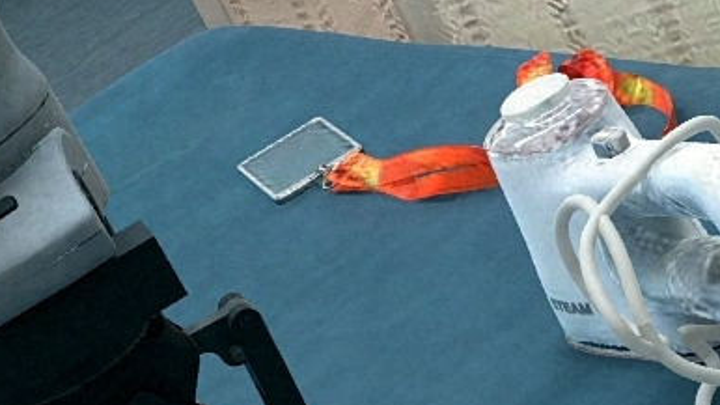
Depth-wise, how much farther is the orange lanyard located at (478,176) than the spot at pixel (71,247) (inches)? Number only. 18.6
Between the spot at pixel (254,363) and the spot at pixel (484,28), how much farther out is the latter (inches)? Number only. 33.5
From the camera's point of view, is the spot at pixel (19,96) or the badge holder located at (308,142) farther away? badge holder located at (308,142)
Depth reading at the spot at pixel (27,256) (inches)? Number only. 42.1
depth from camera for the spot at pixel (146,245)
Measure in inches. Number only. 42.8
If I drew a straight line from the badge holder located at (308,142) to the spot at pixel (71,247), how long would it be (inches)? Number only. 26.2
